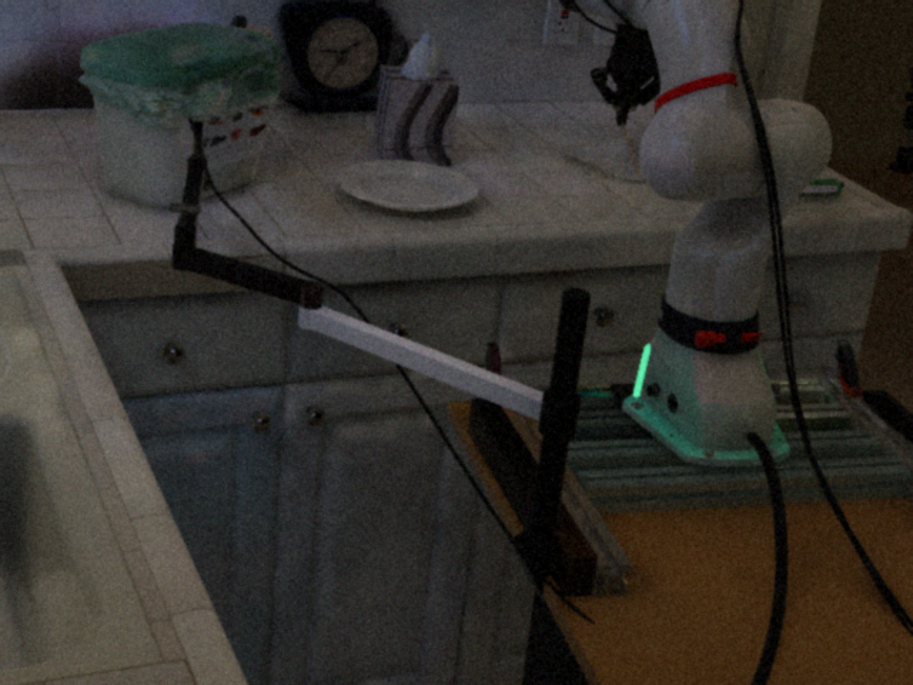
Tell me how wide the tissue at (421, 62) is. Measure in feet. Roughly 0.2 feet.
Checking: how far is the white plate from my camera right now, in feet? Roughly 7.8 feet.
